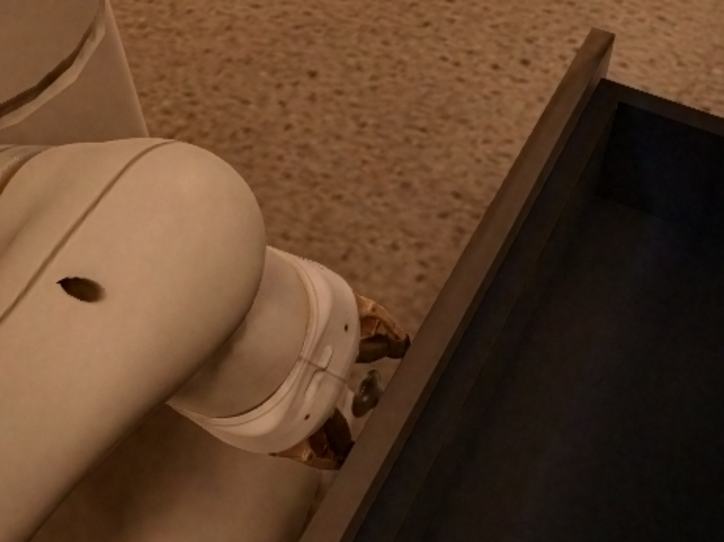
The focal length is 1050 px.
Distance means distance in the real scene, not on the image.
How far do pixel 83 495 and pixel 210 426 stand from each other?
0.192 m

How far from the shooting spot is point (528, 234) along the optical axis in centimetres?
62.6

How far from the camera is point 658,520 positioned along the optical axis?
616mm

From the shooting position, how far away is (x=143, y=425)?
60.4 cm

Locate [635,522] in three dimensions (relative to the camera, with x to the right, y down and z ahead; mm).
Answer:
(161, 148, 616)

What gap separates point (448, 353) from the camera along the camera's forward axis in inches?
22.51

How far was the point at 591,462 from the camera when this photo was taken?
0.639 metres

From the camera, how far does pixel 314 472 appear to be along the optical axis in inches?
33.10

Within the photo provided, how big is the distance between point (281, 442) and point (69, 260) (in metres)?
0.193

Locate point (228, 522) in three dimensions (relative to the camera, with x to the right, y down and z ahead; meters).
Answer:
(-0.092, 0.174, 0.736)

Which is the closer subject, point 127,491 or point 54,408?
point 54,408

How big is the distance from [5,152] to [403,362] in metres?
0.251

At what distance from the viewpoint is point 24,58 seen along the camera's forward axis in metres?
0.404

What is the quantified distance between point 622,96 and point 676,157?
57 millimetres

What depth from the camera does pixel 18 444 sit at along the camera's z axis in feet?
0.910

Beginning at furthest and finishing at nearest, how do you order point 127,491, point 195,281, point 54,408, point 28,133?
point 127,491 → point 28,133 → point 195,281 → point 54,408

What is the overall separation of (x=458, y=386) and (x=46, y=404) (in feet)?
1.016

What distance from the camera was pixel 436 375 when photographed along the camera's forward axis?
562 millimetres

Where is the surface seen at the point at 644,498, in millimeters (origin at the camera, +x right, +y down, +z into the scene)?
(169, 136, 625)

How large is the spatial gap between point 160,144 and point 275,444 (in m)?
0.179

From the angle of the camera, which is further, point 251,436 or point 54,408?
point 251,436

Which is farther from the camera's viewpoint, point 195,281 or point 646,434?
point 646,434

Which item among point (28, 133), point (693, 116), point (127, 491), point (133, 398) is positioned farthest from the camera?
point (693, 116)
